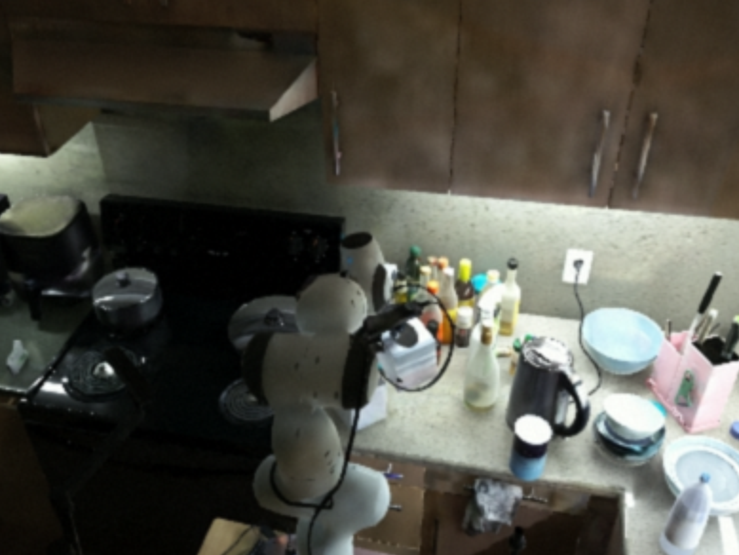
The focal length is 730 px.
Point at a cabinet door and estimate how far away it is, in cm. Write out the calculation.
Pixel: (567, 80)
Edge pixels: (458, 70), (632, 81)
Apparent size = √((632 − 458)² + (81 − 70)²) = 174 px
Physical size ≈ 35.3 cm
Distance from the camera = focal length × physical size ÷ apparent size = 730 × 35.3 ÷ 174 = 148.1 cm
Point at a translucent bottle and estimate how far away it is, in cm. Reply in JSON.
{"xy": [483, 358], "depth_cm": 186.1}
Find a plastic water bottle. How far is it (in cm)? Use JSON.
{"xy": [690, 514], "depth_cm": 151.3}
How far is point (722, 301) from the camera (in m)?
2.090
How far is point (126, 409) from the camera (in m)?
1.924
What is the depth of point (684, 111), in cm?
150.1
